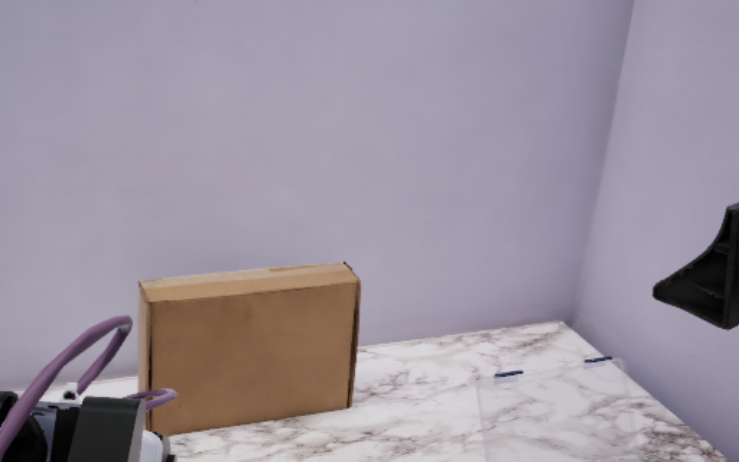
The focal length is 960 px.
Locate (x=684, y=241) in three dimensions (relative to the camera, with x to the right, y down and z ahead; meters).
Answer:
(0.434, 0.015, 1.320)

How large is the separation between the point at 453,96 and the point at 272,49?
10.67 inches

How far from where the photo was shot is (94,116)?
113.7cm

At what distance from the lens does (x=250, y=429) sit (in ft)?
3.90

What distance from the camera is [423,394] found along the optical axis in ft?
4.26

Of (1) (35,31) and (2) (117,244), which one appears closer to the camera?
(1) (35,31)

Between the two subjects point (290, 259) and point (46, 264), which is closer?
point (46, 264)

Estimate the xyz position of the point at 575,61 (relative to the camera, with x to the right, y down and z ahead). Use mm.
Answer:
(294, -242, 1369)

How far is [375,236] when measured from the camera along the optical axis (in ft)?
4.45

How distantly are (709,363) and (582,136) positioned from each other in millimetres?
374

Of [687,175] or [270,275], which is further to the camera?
[687,175]

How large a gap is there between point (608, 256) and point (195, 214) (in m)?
0.64

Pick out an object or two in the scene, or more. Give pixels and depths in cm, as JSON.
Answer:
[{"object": "brown cardboard box", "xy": [224, 348], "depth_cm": 114.1}]

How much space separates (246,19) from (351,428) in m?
0.52

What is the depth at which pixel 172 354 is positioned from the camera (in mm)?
1117

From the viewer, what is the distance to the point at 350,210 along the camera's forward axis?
52.09 inches

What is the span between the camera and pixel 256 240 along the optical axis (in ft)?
4.21

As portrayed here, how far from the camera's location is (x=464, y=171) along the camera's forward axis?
1371 millimetres
